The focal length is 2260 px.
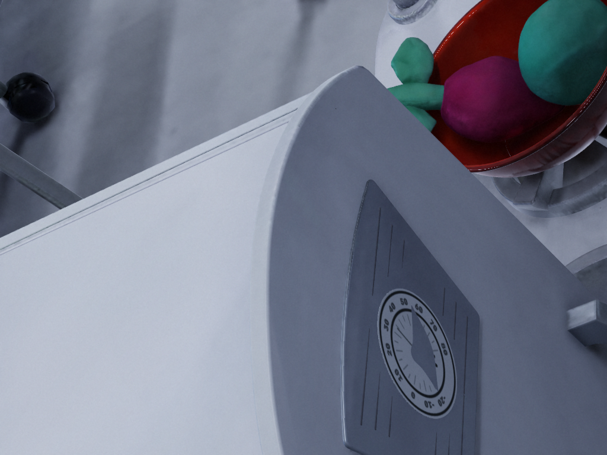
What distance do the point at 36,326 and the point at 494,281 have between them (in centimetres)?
21.0

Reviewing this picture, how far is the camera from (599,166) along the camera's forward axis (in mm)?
1426

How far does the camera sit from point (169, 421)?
0.932 metres

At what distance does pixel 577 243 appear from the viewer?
4.619 feet

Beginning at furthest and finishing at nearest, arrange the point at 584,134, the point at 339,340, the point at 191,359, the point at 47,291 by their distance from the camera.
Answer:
the point at 584,134
the point at 47,291
the point at 191,359
the point at 339,340

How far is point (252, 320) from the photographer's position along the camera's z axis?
853 millimetres

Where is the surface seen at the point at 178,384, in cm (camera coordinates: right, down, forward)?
(-5.2, 6.6, 94.3)

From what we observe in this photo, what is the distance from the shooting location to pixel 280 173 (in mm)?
892

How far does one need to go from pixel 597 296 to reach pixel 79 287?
1.545 ft

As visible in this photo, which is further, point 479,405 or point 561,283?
point 561,283

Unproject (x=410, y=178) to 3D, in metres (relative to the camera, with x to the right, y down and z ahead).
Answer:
(0.046, -0.021, 0.977)

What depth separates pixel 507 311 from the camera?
1007mm

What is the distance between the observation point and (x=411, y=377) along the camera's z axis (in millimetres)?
916

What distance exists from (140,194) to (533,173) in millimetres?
424

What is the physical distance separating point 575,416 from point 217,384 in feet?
0.620

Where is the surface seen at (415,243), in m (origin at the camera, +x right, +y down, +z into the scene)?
(0.048, 0.007, 0.958)

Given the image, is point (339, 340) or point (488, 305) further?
point (488, 305)

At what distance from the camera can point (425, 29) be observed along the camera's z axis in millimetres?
1635

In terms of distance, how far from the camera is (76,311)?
1.020 meters

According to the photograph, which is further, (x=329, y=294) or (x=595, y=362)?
(x=595, y=362)

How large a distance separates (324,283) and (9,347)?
0.208 meters

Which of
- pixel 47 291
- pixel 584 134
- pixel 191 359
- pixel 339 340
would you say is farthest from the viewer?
pixel 584 134

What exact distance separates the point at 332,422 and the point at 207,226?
16.1 centimetres
